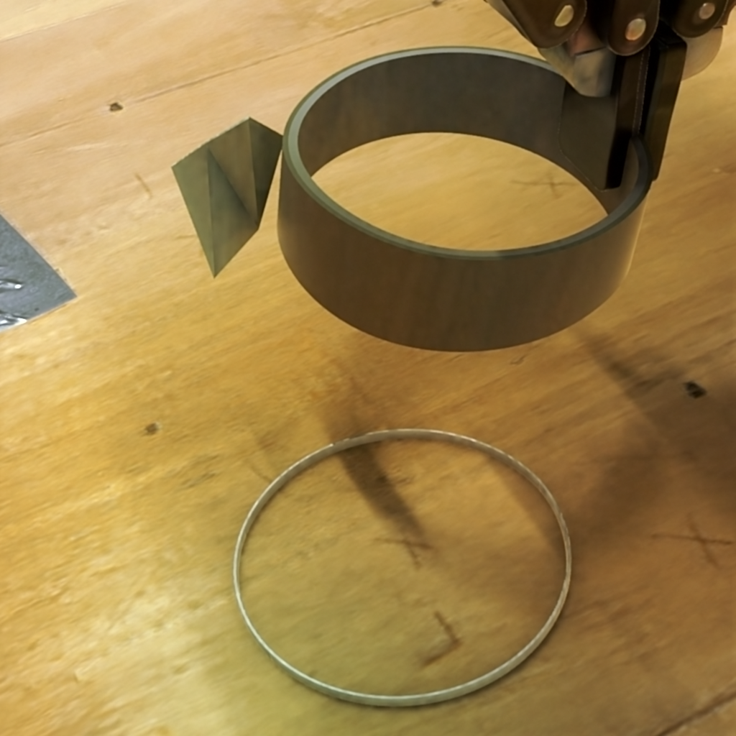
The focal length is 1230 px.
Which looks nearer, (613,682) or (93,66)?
(613,682)

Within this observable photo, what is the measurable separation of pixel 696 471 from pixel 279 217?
0.391 feet

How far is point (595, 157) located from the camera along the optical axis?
0.28 m

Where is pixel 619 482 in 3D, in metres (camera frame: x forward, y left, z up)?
(0.302, -0.062, -0.028)

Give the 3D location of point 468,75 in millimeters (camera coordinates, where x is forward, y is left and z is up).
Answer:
(302, -25, 72)

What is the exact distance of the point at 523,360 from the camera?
0.34 metres

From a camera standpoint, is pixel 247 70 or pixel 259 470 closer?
pixel 259 470

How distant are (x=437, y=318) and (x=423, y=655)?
0.248ft

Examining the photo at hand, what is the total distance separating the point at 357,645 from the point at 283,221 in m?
0.10

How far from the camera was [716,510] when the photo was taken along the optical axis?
0.29m

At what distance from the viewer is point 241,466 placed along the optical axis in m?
0.32

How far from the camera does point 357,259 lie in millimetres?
252

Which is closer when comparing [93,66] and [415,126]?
[415,126]

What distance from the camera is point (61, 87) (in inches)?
18.36

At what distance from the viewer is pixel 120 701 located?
0.27 meters

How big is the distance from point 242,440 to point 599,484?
93 millimetres

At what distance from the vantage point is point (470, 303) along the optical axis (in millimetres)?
249
